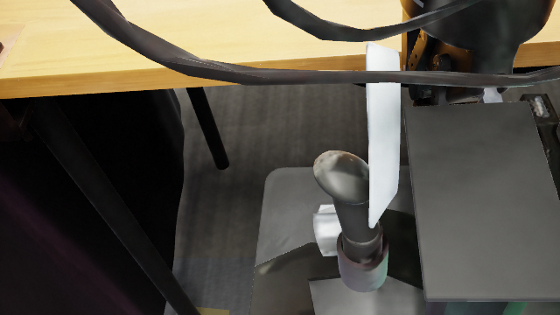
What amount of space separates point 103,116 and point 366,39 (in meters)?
0.944

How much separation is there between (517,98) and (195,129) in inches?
37.46

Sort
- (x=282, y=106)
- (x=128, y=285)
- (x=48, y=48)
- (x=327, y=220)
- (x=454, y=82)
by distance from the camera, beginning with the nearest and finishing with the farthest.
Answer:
(x=454, y=82) → (x=327, y=220) → (x=48, y=48) → (x=128, y=285) → (x=282, y=106)

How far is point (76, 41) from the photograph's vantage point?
0.520 meters

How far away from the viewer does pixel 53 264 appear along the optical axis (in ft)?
2.579

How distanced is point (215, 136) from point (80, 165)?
0.693 metres

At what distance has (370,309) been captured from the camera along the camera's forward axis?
33.5cm

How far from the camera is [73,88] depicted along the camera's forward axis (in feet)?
1.664

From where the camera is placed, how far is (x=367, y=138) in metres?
1.493

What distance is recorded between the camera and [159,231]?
124.4 centimetres

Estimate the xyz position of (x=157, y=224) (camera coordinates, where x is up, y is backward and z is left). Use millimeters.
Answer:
(-158, -1238, 288)

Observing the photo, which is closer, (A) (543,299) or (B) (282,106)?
(A) (543,299)

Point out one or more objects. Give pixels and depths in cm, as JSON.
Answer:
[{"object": "dark upright handle", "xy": [346, 183], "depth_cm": 27.5}]

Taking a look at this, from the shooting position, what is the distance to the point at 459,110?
0.735ft

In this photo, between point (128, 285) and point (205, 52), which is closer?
point (205, 52)

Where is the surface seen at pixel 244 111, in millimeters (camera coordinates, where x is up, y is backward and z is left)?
(142, -1623, 110)

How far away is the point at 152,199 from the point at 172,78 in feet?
2.565

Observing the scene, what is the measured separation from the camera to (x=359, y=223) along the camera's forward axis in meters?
0.293
